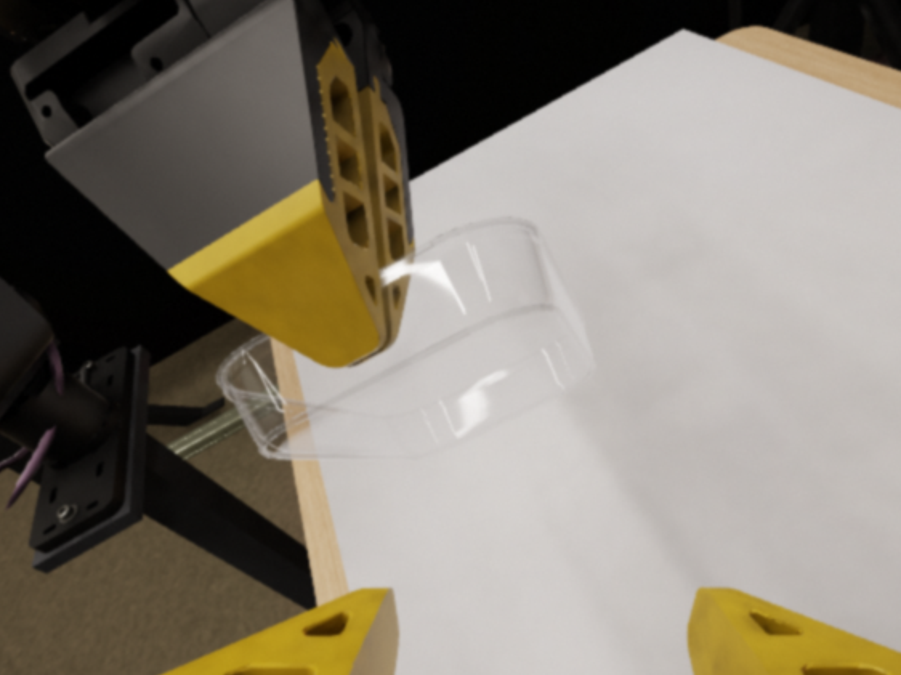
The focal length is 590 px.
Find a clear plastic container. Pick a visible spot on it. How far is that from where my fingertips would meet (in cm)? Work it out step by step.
Where the fingertips would meet: at (544, 609), depth ≈ 9.8 cm
Clear plastic container: at (472, 318), depth ≈ 13.3 cm
Forward = object depth − fingertip depth = 13.3 − 9.8 = 3.5 cm
Right of the fingertips ≈ -1.4 cm
Down from the fingertips ≈ -5.3 cm
Distance = √(forward² + right² + down²) = √(3.5² + (-1.4)² + (-5.3)²) = 6.5 cm
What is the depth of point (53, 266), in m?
1.24
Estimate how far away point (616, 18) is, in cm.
128.1
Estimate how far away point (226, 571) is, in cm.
118.5
